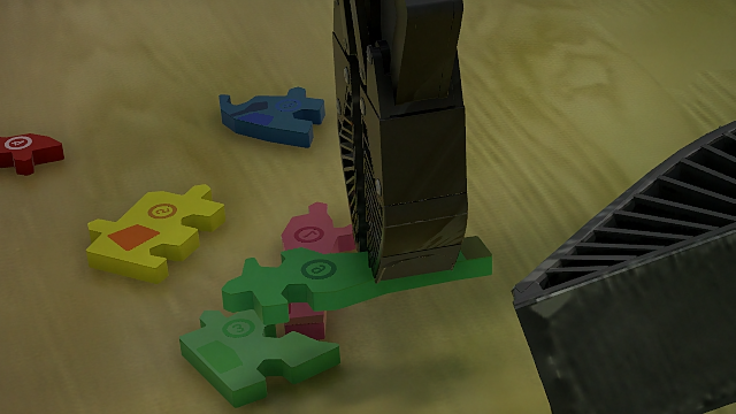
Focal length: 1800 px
The range from the camera to the point at (691, 159) is 238 mm.
For the point at (447, 174) versus the point at (665, 171), closer to the camera is the point at (665, 171).
The photo places the point at (329, 222) at a depth of 670 mm.
The point at (354, 140) lies at roughly 551 mm from the camera.
The estimated depth of the point at (567, 395) from the camera is 229 mm.
